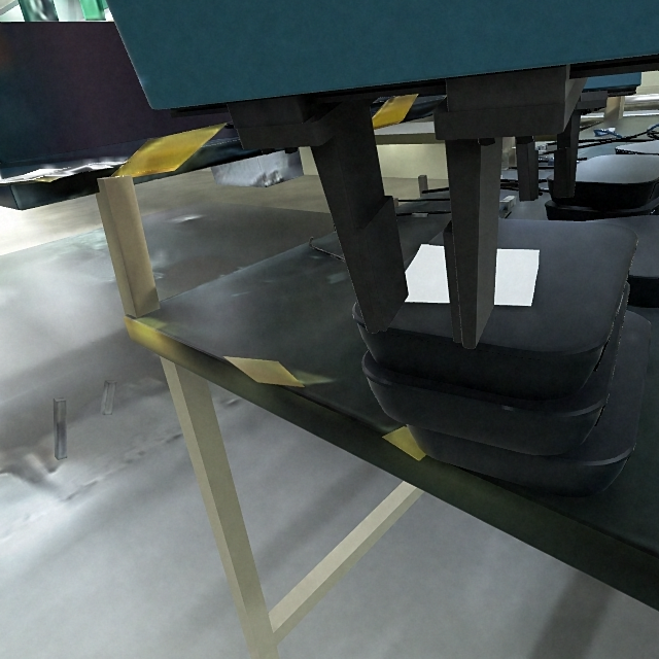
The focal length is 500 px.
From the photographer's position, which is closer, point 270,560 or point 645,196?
point 645,196

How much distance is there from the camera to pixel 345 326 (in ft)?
1.374

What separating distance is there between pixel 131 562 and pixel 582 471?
1232 mm

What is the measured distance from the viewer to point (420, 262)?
10.93 inches

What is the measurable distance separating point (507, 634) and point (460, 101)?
42.35 inches

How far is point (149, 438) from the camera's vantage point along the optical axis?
1.626 m

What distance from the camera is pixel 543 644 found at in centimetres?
91.4

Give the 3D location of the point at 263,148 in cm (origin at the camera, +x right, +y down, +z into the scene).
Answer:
(-1.8, -5.0, 14.0)

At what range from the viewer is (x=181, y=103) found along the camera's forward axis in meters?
0.137

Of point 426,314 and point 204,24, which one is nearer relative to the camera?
point 204,24

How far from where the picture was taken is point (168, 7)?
121mm

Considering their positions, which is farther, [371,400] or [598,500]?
[371,400]

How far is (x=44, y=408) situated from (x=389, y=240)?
6.701 ft

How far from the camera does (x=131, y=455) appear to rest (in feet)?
5.100

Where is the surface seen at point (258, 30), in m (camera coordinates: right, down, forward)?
(-0.016, -0.067, 0.114)

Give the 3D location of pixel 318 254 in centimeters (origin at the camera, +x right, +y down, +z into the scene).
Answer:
(-1.3, -9.0, 60.6)

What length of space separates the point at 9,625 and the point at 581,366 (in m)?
1.331

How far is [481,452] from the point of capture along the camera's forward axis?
23.6 cm

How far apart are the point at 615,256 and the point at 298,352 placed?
0.728 ft

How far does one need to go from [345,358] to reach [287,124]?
25.2 centimetres

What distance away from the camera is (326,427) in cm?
32.5

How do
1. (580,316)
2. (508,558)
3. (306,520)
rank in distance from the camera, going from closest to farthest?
1. (580,316)
2. (508,558)
3. (306,520)

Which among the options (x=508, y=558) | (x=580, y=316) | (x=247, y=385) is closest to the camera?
(x=580, y=316)
